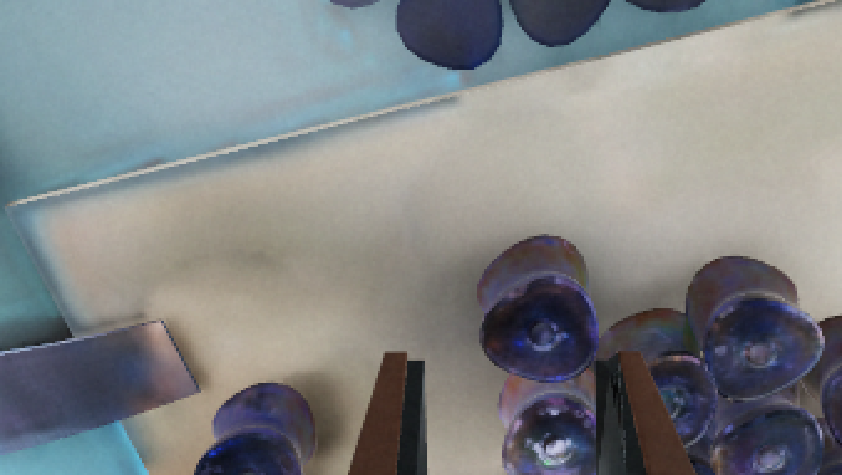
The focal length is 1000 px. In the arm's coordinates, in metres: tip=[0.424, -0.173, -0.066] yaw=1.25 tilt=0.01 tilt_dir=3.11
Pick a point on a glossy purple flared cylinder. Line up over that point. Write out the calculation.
Glossy purple flared cylinder: at (527, 307)
Where the gripper would land: (508, 372)
Offset right in the picture ≈ 0.003 m
Offset up in the picture ≈ 0.015 m
Picture right, in the arm's axes = (cos(yaw), sin(yaw)) = (cos(1.25), sin(1.25)) = (0.315, 0.949)
Picture up, in the arm's axes = (-sin(yaw), cos(yaw)) = (-0.949, 0.315)
Move = offset right · picture right + offset up · picture up = 0.003 · (0.315, 0.949) + 0.015 · (-0.949, 0.315) = (-0.013, 0.008) m
Goal = tip + move = (0.424, -0.173) + (-0.013, 0.008) = (0.411, -0.165) m
Length of the move = √((-0.013)² + 0.008²) = 0.015 m
Lined up before the move (within 0.02 m)? 0.015 < 0.02, so yes
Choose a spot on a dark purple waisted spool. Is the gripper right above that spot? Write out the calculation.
Dark purple waisted spool: at (271, 441)
Where the gripper would land: (508, 372)
Offset right in the picture ≈ -0.048 m
Offset up in the picture ≈ -0.016 m
Picture right, in the arm's axes = (cos(yaw), sin(yaw)) = (cos(1.25), sin(1.25)) = (0.315, 0.949)
Picture up, in the arm's axes = (-sin(yaw), cos(yaw)) = (-0.949, 0.315)
Move = offset right · picture right + offset up · picture up = -0.048 · (0.315, 0.949) + (-0.016) · (-0.949, 0.315) = (0.000, -0.051) m
Goal = tip + move = (0.424, -0.173) + (0.000, -0.051) = (0.424, -0.224) m
Length of the move = √(0.000² + (-0.051)²) = 0.051 m
Lined up (within 0.02 m)? 0.051 ≥ 0.02, so no
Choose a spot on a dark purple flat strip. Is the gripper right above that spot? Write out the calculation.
Dark purple flat strip: at (3, 394)
Where the gripper would land: (508, 372)
Offset right in the picture ≈ -0.113 m
Offset up in the picture ≈ -0.019 m
Picture right, in the arm's axes = (cos(yaw), sin(yaw)) = (cos(1.25), sin(1.25)) = (0.315, 0.949)
Picture up, in the arm's axes = (-sin(yaw), cos(yaw)) = (-0.949, 0.315)
Move = offset right · picture right + offset up · picture up = -0.113 · (0.315, 0.949) + (-0.019) · (-0.949, 0.315) = (-0.018, -0.113) m
Goal = tip + move = (0.424, -0.173) + (-0.018, -0.113) = (0.406, -0.286) m
Length of the move = √((-0.018)² + (-0.113)²) = 0.114 m
Lined up (within 0.02 m)? 0.114 ≥ 0.02, so no
